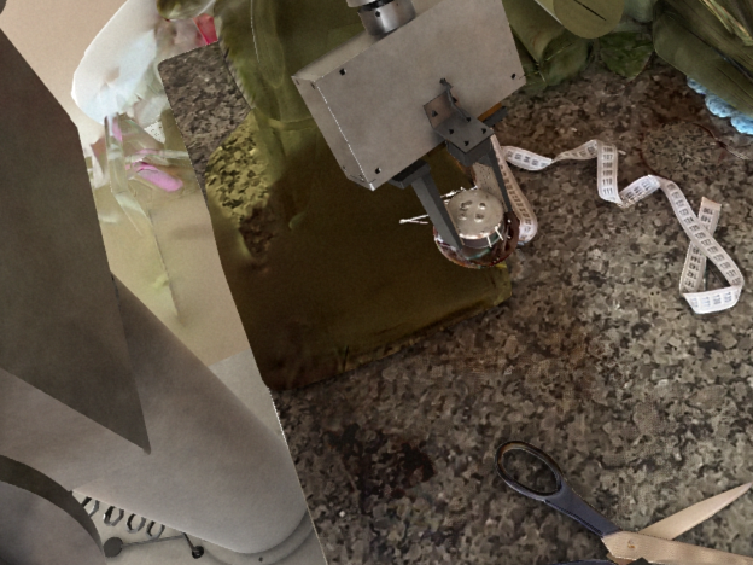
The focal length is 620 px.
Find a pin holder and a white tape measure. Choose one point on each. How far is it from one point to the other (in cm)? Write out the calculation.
Pin holder: pixel (485, 245), depth: about 51.2 cm
White tape measure: pixel (692, 286), depth: about 55.4 cm
Offset across the image: about 19.0 cm
Depth offset = 55.4 - 51.2 = 4.2 cm
Total distance = sqrt(offset across the image^2 + depth offset^2) = sqrt(19.0^2 + 4.2^2) = 19.5 cm
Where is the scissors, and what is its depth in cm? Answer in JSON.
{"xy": [657, 549], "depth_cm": 44.7}
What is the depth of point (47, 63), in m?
1.911
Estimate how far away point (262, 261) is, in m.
0.592
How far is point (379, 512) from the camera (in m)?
0.481
